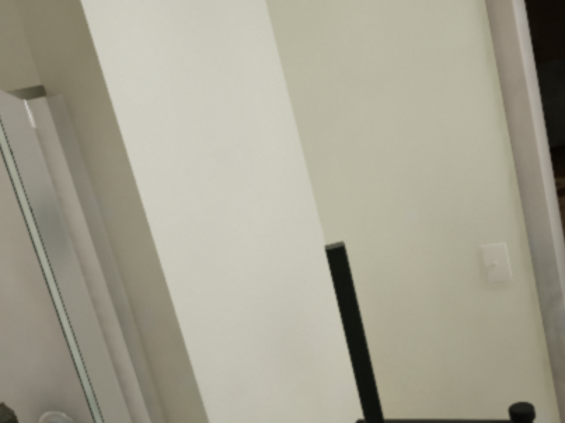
Measured from the camera, the surface at (344, 343) is 2.47 meters away.
From the camera's viewpoint, the closer of the surface at (112, 220) and the shower door at (59, 296) is the shower door at (59, 296).
The surface at (132, 364) sits 1.86 meters from the camera.
Relative to the camera, the surface at (257, 114) sits at a depth of 2.18 meters.
In this image, the depth of the surface at (484, 271) is roughly 2.23 meters.
The z-distance from the camera to the surface at (505, 399) is 2.31 meters.
The photo places the surface at (354, 31) at a depth of 2.21 meters.
